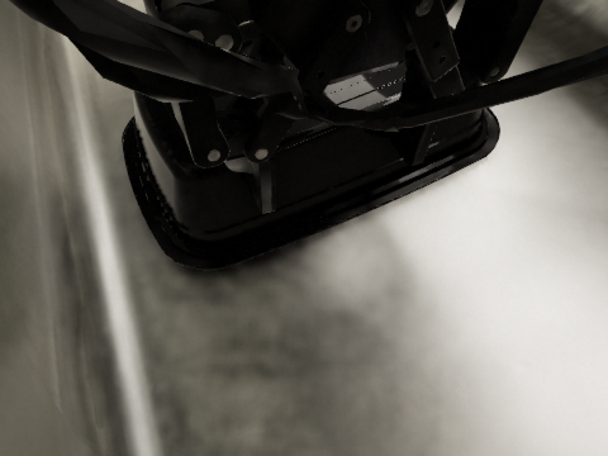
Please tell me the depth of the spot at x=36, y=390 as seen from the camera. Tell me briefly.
I'd say 15.5cm.
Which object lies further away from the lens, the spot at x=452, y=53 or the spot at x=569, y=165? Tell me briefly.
The spot at x=569, y=165, by depth.
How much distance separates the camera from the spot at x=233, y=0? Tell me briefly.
Maybe 13.5cm.
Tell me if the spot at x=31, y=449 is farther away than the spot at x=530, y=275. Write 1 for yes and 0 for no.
0
